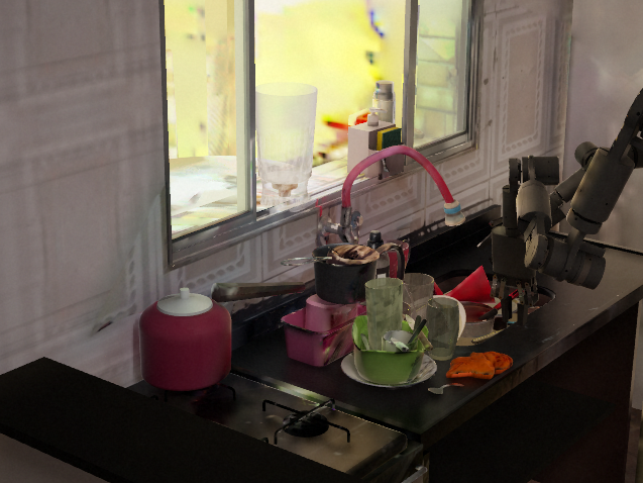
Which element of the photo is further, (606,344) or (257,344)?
(606,344)

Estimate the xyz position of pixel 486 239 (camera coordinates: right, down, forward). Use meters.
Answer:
(0.402, -0.004, 3.046)

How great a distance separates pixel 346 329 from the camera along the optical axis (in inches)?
104.70

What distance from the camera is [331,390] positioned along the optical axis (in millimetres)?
2530

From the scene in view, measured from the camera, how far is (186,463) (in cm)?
193.5

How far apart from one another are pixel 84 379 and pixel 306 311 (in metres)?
0.613

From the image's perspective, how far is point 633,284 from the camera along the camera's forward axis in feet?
10.224

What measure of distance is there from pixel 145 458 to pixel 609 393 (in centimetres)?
184.6

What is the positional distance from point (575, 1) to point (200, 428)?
6.860 feet

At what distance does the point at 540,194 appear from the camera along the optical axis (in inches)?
95.40

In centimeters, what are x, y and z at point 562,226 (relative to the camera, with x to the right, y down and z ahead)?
(74.6, -4.5, 385.2)

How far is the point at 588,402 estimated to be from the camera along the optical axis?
135.95 inches

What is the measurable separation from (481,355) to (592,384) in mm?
951

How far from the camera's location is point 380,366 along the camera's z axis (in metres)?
2.491

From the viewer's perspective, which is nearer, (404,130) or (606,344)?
(404,130)

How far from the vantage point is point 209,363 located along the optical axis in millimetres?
2394

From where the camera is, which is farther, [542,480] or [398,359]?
[542,480]

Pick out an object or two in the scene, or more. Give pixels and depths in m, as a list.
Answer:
- red pressure cooker [169,344]: 2.365 m
- pink plastic tub [304,342]: 2.623 m
- blender jug [289,172]: 2.824 m
- black pot [346,287]: 2.622 m
